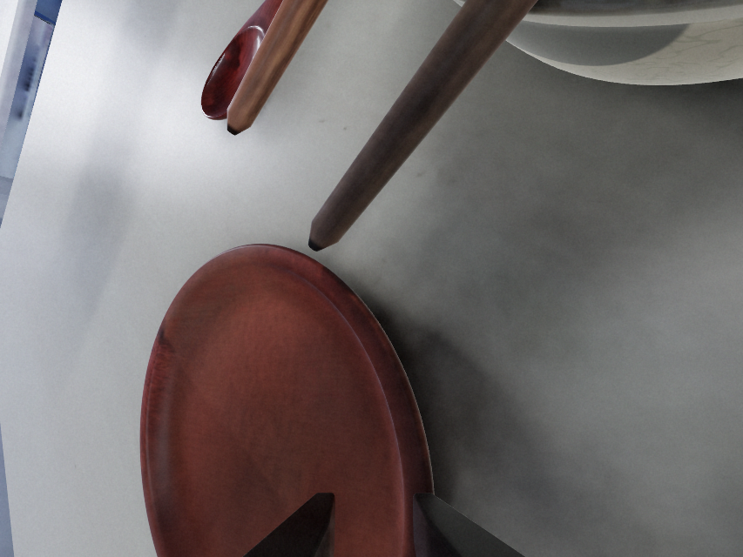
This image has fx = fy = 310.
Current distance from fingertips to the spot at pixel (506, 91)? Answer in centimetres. around 11.7 cm
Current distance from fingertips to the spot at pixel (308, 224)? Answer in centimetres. around 10.0 cm
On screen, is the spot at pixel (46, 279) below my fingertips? no
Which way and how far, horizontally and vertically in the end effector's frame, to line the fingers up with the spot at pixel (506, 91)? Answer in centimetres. right: 4.0 cm, up: 10.9 cm
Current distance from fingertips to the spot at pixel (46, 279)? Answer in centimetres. around 43.0 cm
